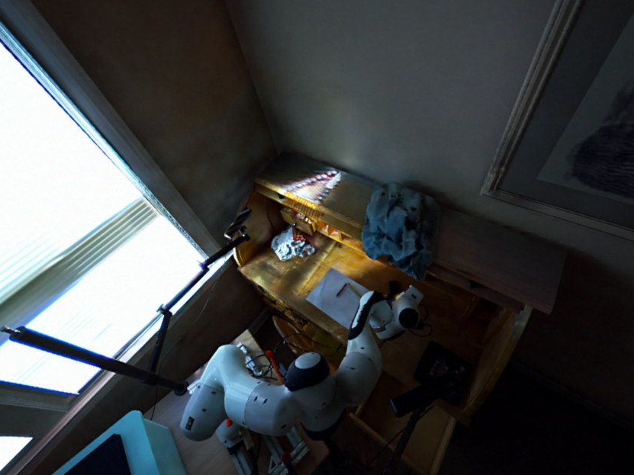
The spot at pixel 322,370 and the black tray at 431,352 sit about 0.667 m from each other.
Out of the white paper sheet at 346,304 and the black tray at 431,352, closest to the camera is the black tray.
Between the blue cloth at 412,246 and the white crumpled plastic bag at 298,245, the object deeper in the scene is the white crumpled plastic bag.
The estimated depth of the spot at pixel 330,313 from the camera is 1.361 m.
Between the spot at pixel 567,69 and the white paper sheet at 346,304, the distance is 1.122 m.
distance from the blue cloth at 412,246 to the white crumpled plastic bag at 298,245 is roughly 0.746 m
